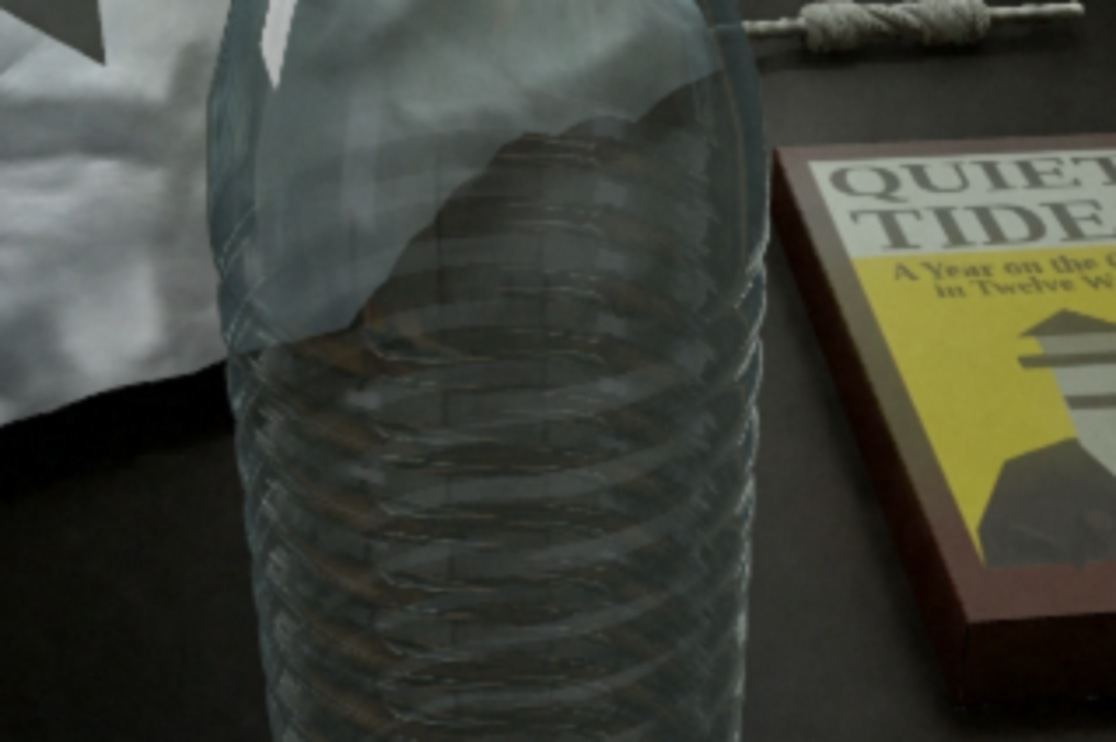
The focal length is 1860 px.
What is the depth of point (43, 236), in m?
0.410
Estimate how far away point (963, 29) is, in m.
0.583
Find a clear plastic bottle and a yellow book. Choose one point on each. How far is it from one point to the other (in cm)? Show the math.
Clear plastic bottle: at (467, 705), depth ~ 20.2 cm
Yellow book: at (1082, 365), depth ~ 39.2 cm
Difference across the image ~ 11.4 cm
Depth difference = 39.2 - 20.2 = 19.0 cm
Straight-line distance = sqrt(difference across the image**2 + depth difference**2) = sqrt(11.4**2 + 19.0**2) = 22.2 cm
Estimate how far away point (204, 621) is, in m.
0.348
